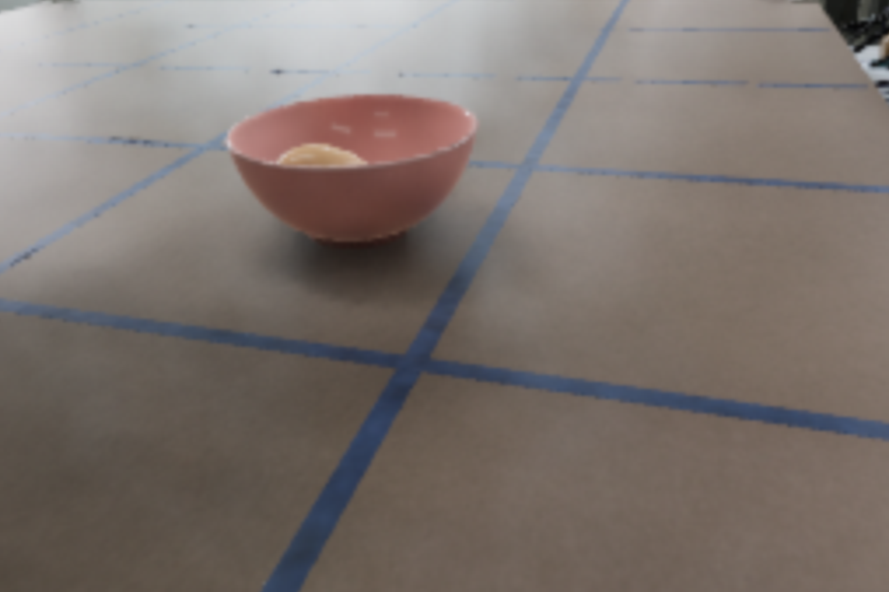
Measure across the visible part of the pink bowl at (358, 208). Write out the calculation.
True size ≈ 11.3 cm
Edges: (238, 171), (465, 171)
Size in pixels = 465 - 238 = 227 px
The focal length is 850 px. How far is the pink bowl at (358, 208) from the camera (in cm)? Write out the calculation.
Distance = focal length * true size / size in pixels = 850 * 11.3 / 227 = 42.3 cm
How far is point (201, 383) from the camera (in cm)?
33.9
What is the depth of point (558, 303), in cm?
38.4
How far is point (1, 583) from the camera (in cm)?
24.7
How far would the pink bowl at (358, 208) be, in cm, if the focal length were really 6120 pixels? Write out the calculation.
Distance = focal length * true size / size in pixels = 6120 * 11.3 / 227 = 304.7 cm
